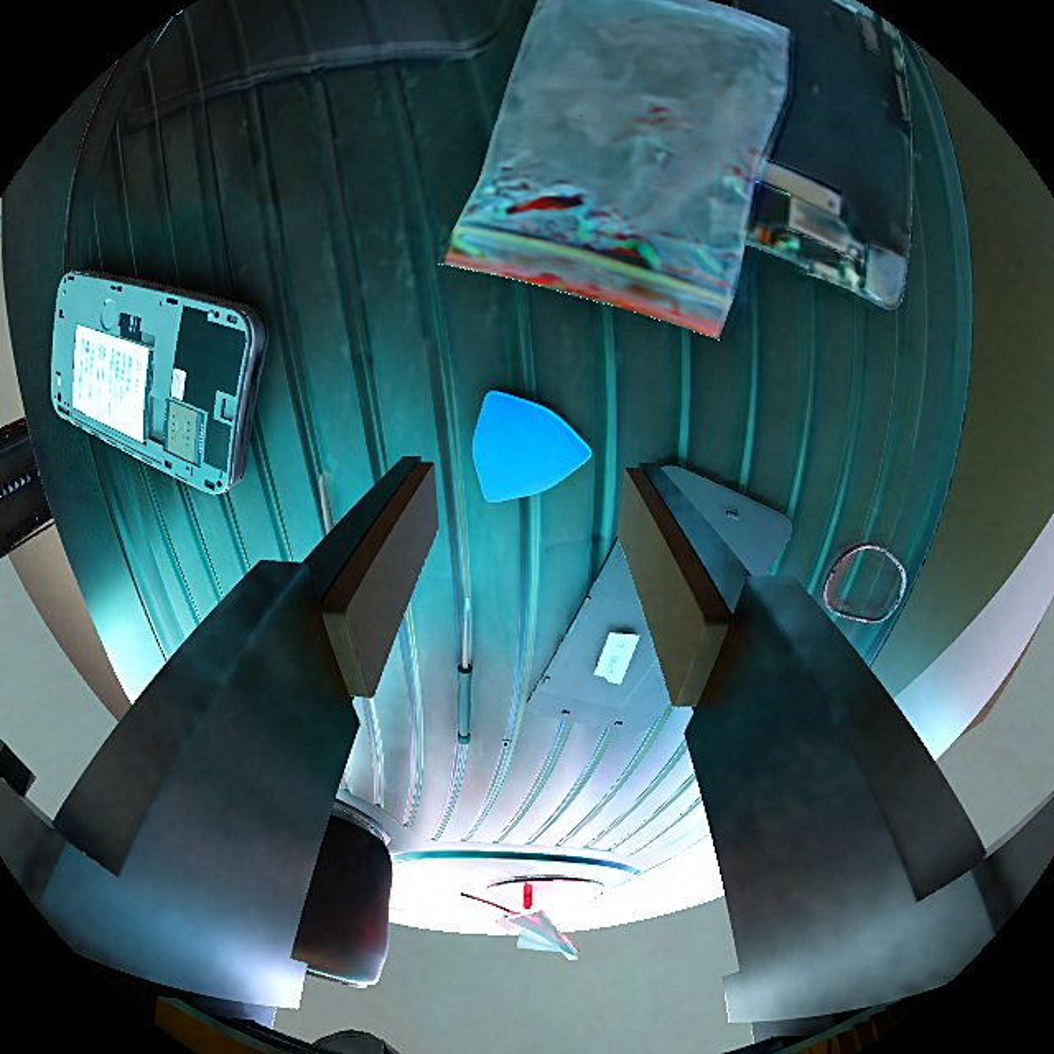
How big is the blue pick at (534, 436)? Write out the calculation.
True size ≈ 2.7 cm
Opposite edges: (472, 452), (571, 428)
Size in the image = √((571 - 472)² + (452 - 428)²) = 102 px
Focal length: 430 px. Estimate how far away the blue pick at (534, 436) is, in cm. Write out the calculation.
Depth = focal length × true size / size in the image = 430 × 2.7 / 102 = 11.4 cm
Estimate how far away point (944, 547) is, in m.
0.127
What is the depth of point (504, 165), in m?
0.076
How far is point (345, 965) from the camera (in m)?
0.136
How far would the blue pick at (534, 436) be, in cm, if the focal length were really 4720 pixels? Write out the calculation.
Depth = focal length × true size / size in the image = 4720 × 2.7 / 102 = 124.9 cm
